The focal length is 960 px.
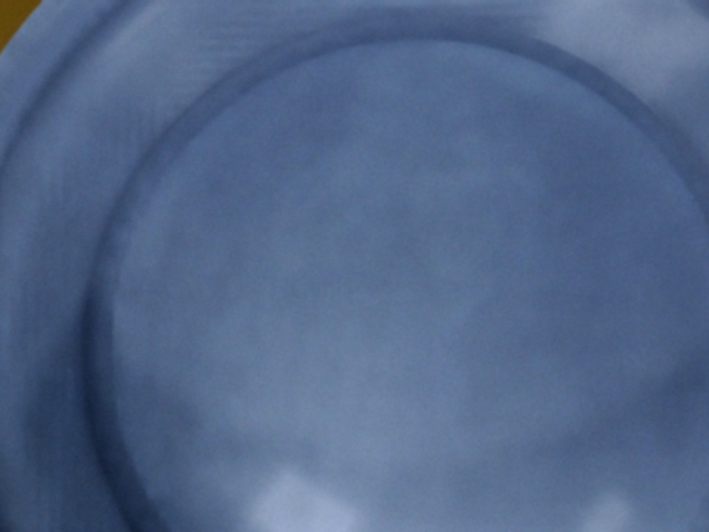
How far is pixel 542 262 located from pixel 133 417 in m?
0.04

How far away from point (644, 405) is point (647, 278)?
0.039 feet

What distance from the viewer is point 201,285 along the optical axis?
0.298 feet

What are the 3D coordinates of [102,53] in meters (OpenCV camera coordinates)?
(-0.022, -0.018, 0.084)

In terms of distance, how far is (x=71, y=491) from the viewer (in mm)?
84

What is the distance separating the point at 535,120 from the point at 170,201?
0.04m

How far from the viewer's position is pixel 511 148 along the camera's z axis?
93 mm

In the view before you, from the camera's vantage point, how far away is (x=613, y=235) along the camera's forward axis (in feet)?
0.30

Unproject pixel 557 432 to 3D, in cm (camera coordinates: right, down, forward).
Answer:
(1.9, 1.5, 8.9)

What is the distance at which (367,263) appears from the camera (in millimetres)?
91

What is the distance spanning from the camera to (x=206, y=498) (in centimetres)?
8.8

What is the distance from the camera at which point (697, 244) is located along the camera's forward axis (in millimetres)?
91

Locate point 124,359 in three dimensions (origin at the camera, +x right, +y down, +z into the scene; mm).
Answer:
(-21, 9, 90)

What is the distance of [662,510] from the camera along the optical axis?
0.09 meters

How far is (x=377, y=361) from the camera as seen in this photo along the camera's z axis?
9.0 cm

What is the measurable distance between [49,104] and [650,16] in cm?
5.4

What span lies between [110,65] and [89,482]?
3.7cm
